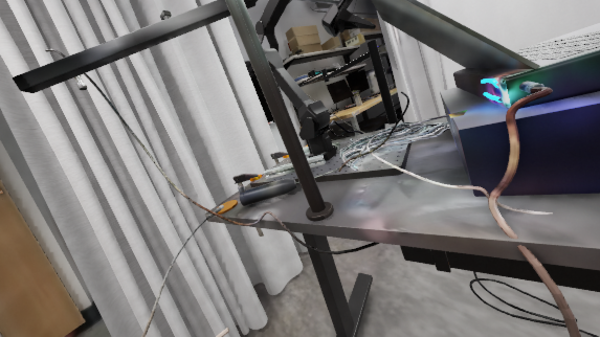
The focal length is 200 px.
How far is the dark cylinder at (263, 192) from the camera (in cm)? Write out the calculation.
Real size: about 15.0 cm
Edges: (238, 196), (296, 188)
Size in pixels = sqrt((296 - 238)^2 + (196 - 188)^2) = 59 px
Depth = focal length * real size / size in pixels = 200 * 15.0 / 59 = 50.8 cm
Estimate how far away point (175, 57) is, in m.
1.04
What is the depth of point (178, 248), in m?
0.86
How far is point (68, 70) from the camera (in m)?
0.30
